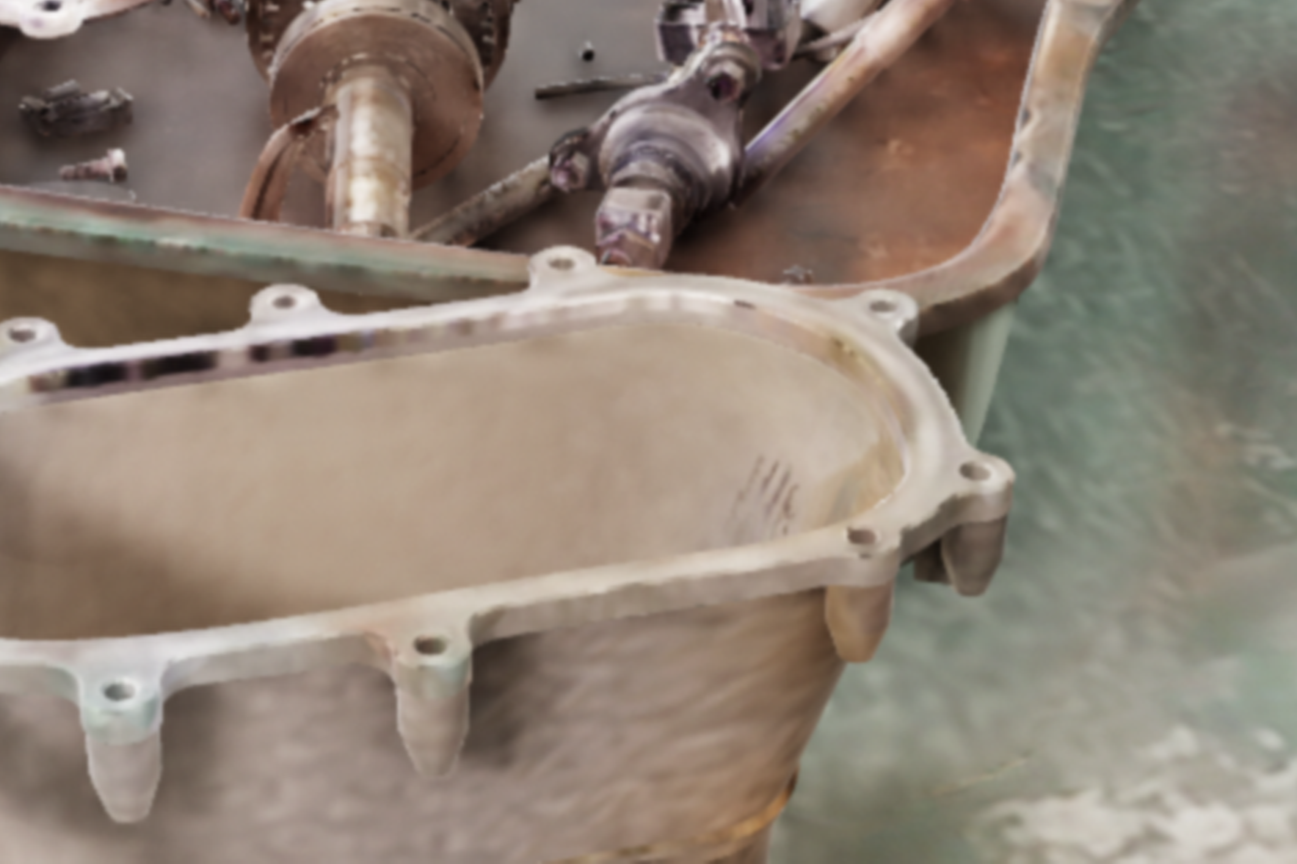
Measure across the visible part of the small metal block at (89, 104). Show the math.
Actual size: about 3.8 cm
Endpoints: (22, 118), (129, 97)
Apparent size = sqrt((129 - 22)^2 + (118 - 97)^2) = 109 px
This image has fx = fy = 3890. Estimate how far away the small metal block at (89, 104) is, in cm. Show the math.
Depth = focal length * actual size / apparent size = 3890 * 3.8 / 109 = 135.6 cm
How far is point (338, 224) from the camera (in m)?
1.201
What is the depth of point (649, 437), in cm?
97.7
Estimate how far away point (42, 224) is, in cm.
108.8
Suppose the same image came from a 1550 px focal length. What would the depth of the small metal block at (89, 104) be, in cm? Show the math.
Depth = focal length * actual size / apparent size = 1550 * 3.8 / 109 = 54.0 cm
